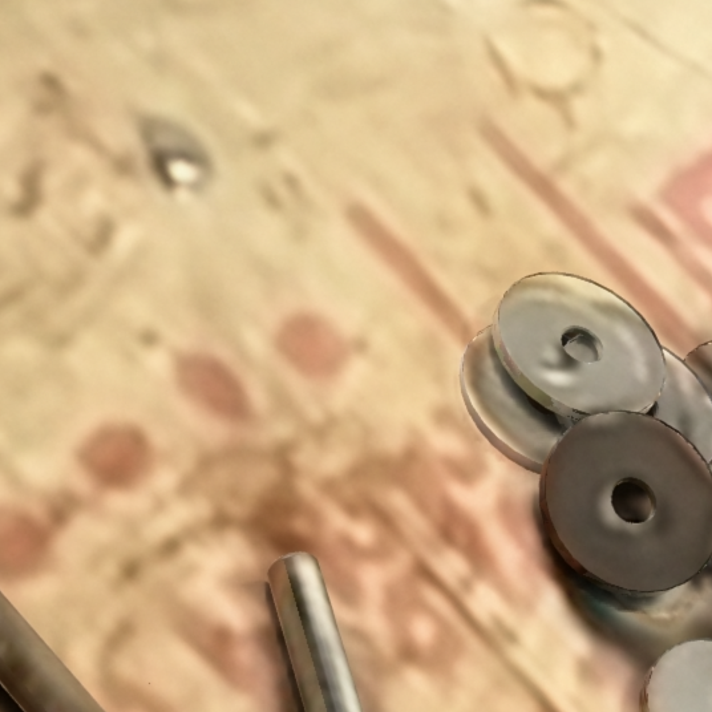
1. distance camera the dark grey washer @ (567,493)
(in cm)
35.7 centimetres
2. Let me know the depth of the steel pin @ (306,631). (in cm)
32.0 centimetres
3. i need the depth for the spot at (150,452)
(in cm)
33.7 centimetres
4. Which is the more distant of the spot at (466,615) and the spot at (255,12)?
The spot at (255,12)
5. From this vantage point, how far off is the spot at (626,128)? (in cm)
41.8 centimetres
